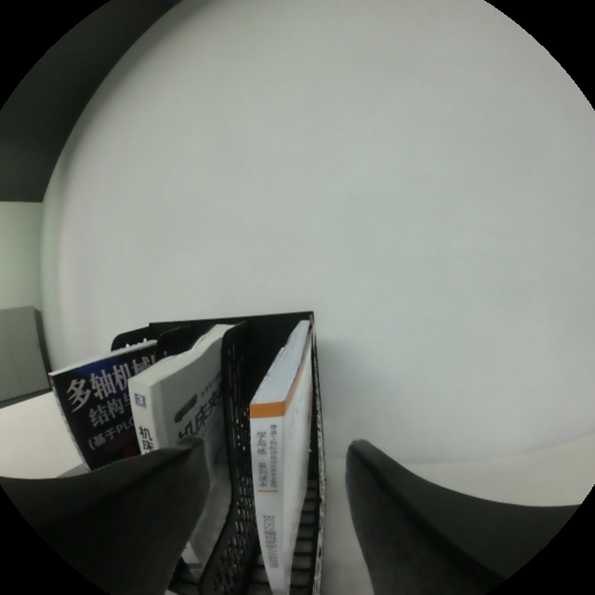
what depth is pixel (470,245) at
1. 24.8 cm
2. 35.3 cm
3. 50.1 cm
1
nearer the camera? pixel (254,109) or pixel (548,312)
1. pixel (548,312)
2. pixel (254,109)
1
What's the camera's distance to pixel (156,357)?
1. 41.2 cm
2. 76.6 cm
3. 12.0 cm
4. 22.2 cm
4
Could you estimate how far pixel (219,372) is from the camera?
1. 4.9 cm
2. 2.3 cm
3. 21.1 cm
4. 10.1 cm
3
What's the distance to pixel (350,383) from the camera position?
1. 33.5 cm
2. 21.9 cm
1
If I'm looking through this camera, how far away is pixel (168,218)?
1. 47.3 cm
2. 145.2 cm
3. 254.2 cm
4. 82.9 cm
1
